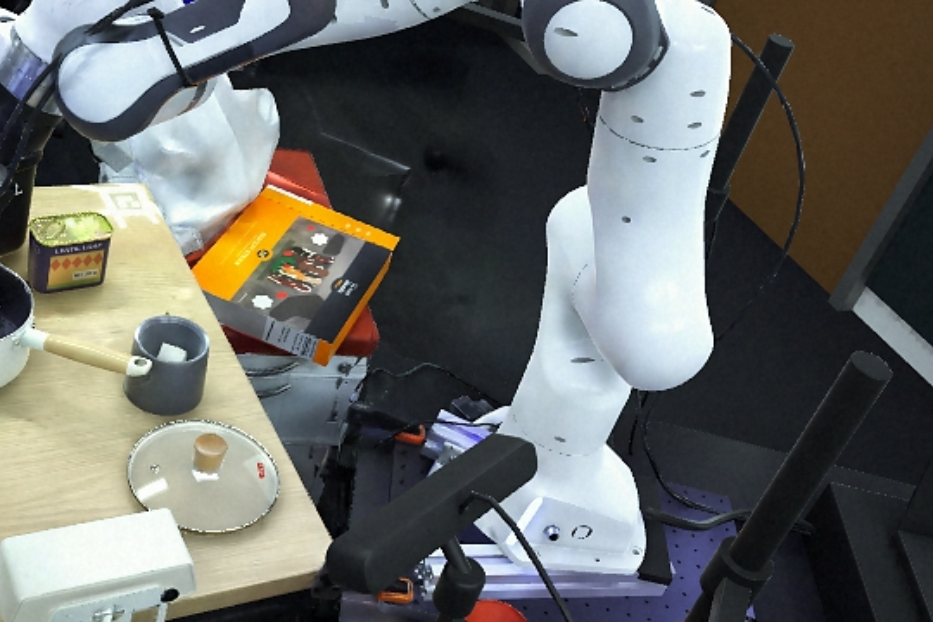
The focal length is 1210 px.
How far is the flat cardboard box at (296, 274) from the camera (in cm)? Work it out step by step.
True size ≈ 26.1 cm
Edge pixels: (217, 241), (366, 304)
Size in pixels = sqrt((366 - 217)^2 + (304 - 241)^2) = 162 px
Depth = focal length * true size / size in pixels = 1210 * 26.1 / 162 = 194.9 cm
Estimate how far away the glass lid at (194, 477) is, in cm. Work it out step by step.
True size ≈ 16.8 cm
Edge pixels: (127, 477), (279, 477)
Size in pixels = 279 - 127 = 152 px
Depth = focal length * true size / size in pixels = 1210 * 16.8 / 152 = 133.7 cm
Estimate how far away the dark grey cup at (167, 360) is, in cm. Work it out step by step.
True size ≈ 11.8 cm
Edge pixels: (158, 414), (175, 316)
Size in pixels = sqrt((175 - 158)^2 + (414 - 316)^2) = 99 px
Depth = focal length * true size / size in pixels = 1210 * 11.8 / 99 = 144.2 cm
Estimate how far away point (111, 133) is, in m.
1.013
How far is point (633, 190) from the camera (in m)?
1.077
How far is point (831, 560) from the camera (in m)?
1.493
